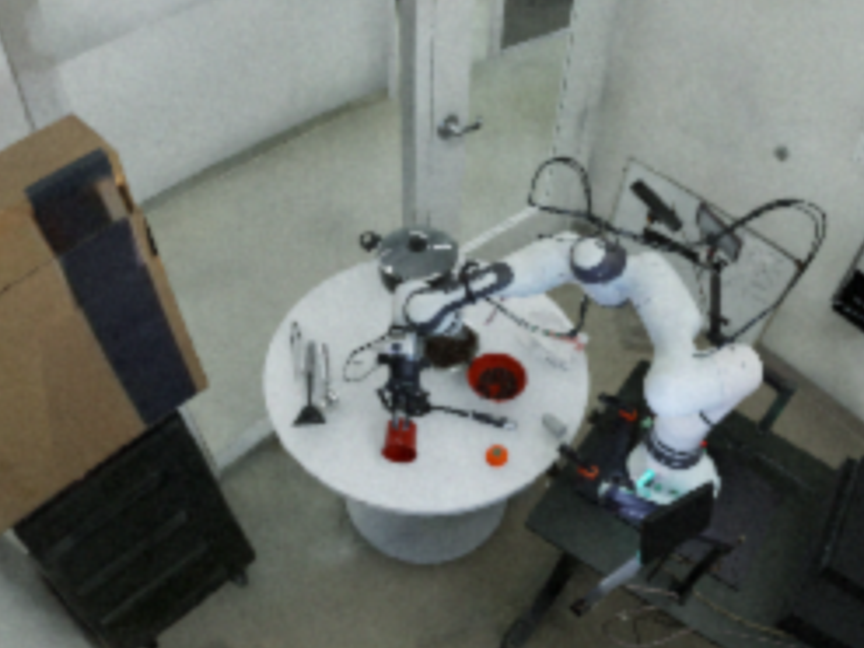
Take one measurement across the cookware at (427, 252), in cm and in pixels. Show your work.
Real span ~ 23.9 cm
Endpoints: (377, 252), (458, 252)
Span in the image = 458 - 377 = 81 px
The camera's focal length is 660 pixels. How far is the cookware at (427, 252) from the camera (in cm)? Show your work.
Depth = focal length * real span / span in the image = 660 * 23.9 / 81 = 194.7 cm
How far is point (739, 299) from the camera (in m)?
2.710
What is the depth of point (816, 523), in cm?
143.1
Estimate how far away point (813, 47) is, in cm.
185.7
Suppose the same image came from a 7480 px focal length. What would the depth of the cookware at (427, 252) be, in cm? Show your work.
Depth = focal length * real span / span in the image = 7480 * 23.9 / 81 = 2207.1 cm
